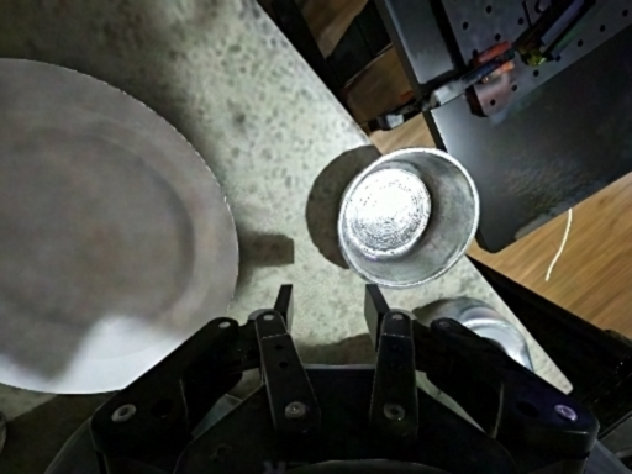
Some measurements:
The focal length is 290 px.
In this image, the depth of the point at 468,347 is roughly 108 millimeters.
Behind the point at 437,404, at a greater camera distance, sits the small silver metal bowl at 393,230, by 178 millimeters.
The direct distance between the small silver metal bowl at 393,230 and the point at 307,347 works out to 143 millimeters.
Looking through the camera, the point at 242,369 is about 125 millimeters away.
The real-world distance between the point at 242,369 and the point at 500,79 is approximately 345 millimeters.
The vector from the point at 437,404 to the point at 64,327 has a length of 288 millimeters.
